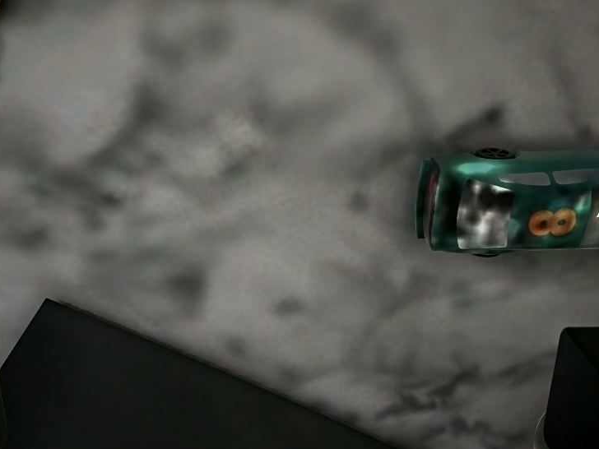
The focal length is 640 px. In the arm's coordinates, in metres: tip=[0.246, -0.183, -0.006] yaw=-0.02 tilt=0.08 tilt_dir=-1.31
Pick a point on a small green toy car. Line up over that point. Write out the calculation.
Small green toy car: at (462, 191)
Going straight down, the gripper lands at: (274, 191)
Offset right in the image ≈ 0.046 m
Offset up in the image ≈ 0.006 m
Image right, in the arm's axes = (cos(yaw), sin(yaw)) = (cos(-0.02), sin(-0.02)) = (1.000, -0.020)
Image up, in the arm's axes = (-sin(yaw), cos(yaw)) = (0.020, 1.000)
Move = offset right × image right + offset up × image up = 0.046 × (1.000, -0.020) + 0.006 × (0.020, 1.000) = (0.046, 0.005) m
Target = tip + move = (0.246, -0.183) + (0.046, 0.005) = (0.292, -0.178) m
Distance to move = √(0.046² + 0.005²) = 0.046 m
Lined up to begin with (within 0.02 m)? 0.046 ≥ 0.02, so no
